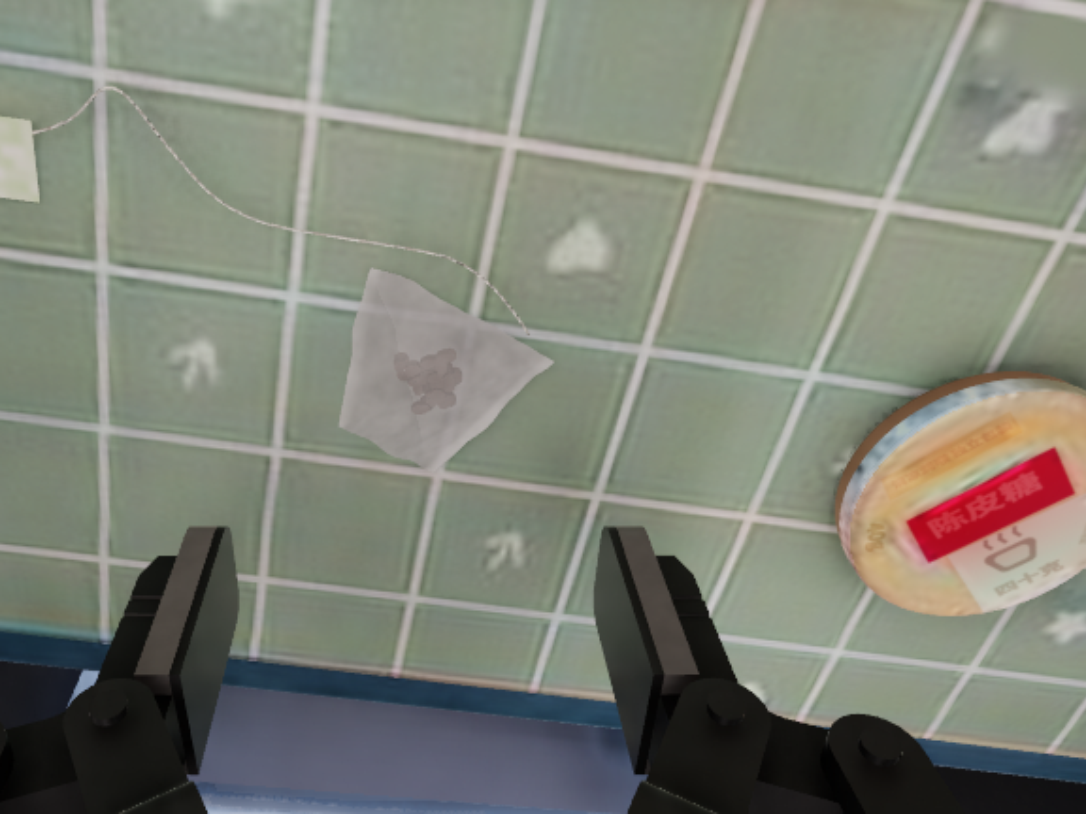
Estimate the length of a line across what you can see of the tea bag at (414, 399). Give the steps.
Real span: about 4.3 cm
Opposite edges: (386, 451), (463, 312)
Span in pixels = sqrt((463 - 386)^2 + (451 - 312)^2) = 159 px
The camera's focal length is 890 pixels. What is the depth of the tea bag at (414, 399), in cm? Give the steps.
Distance from the camera = focal length * real span / span in pixels = 890 * 4.3 / 159 = 24.1 cm
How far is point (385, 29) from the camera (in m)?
0.205
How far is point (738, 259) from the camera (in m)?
0.232
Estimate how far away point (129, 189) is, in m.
0.224
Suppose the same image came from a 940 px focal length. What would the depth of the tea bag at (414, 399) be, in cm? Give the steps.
Distance from the camera = focal length * real span / span in pixels = 940 * 4.3 / 159 = 25.4 cm
